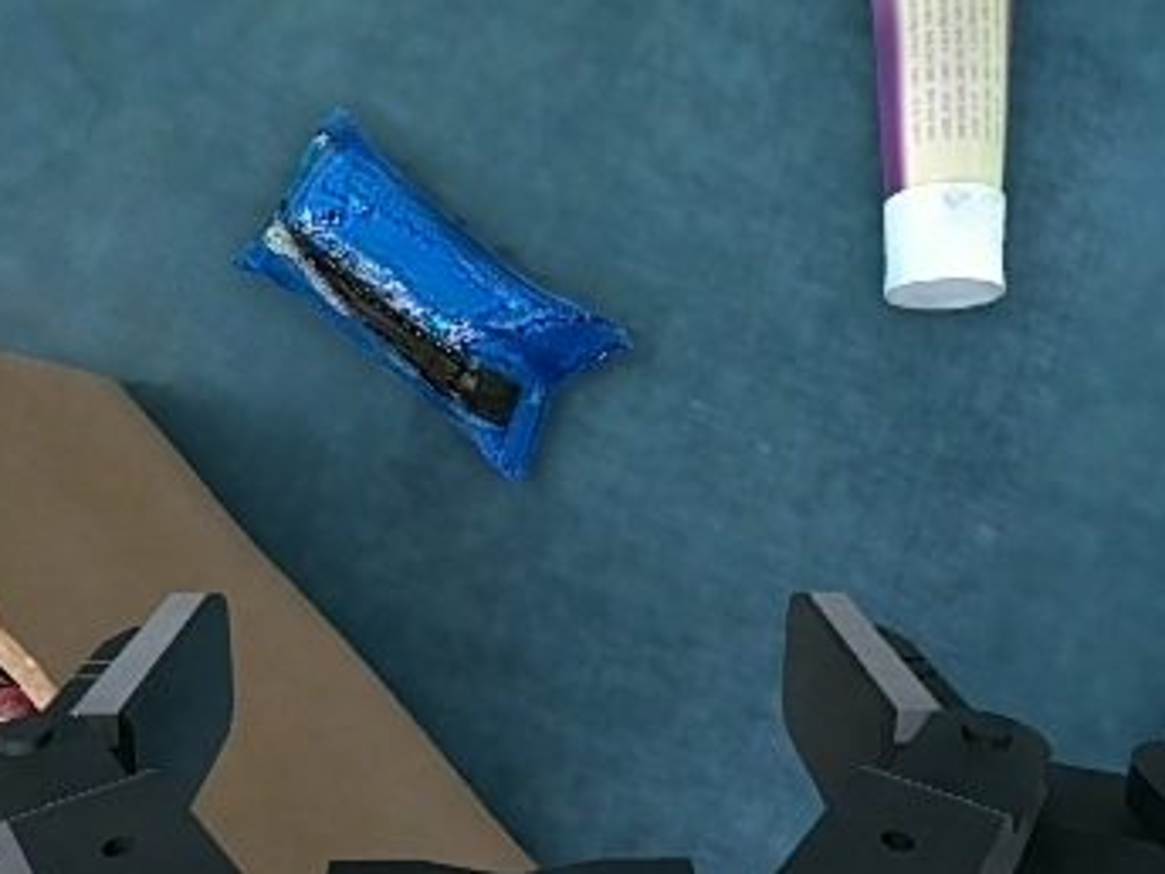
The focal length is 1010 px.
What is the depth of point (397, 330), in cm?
30.3
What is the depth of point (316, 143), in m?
0.32
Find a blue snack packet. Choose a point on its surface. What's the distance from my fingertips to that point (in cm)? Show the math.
Where the fingertips would meet: pixel (509, 641), depth: about 15.2 cm
Blue snack packet: pixel (540, 340), depth: about 31.3 cm
Ahead = object depth - fingertip depth = 31.3 - 15.2 = 16.1 cm
Right of the fingertips: about 0.7 cm
Down from the fingertips: about -5.9 cm
Straight-line distance = sqrt(ahead^2 + right^2 + down^2) = sqrt(16.1^2 + 0.7^2 + (-5.9)^2) = 17.2 cm
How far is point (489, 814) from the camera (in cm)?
32.1
